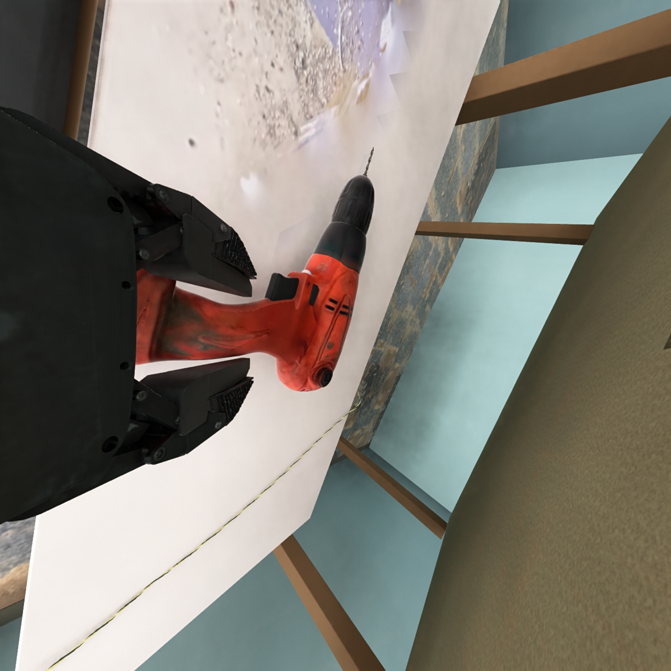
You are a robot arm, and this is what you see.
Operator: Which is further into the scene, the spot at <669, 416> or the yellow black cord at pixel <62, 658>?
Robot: the yellow black cord at pixel <62, 658>
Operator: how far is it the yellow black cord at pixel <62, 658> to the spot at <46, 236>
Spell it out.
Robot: forty-four centimetres
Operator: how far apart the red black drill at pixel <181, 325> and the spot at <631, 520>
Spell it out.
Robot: thirty-four centimetres
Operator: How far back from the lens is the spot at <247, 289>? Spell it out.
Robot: seventeen centimetres
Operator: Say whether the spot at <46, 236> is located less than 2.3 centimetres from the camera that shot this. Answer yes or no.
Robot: no
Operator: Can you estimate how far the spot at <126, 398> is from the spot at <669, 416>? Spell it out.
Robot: thirty-four centimetres
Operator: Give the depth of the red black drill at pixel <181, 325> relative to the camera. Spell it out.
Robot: thirteen centimetres
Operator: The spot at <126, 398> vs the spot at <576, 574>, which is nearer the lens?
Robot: the spot at <126, 398>
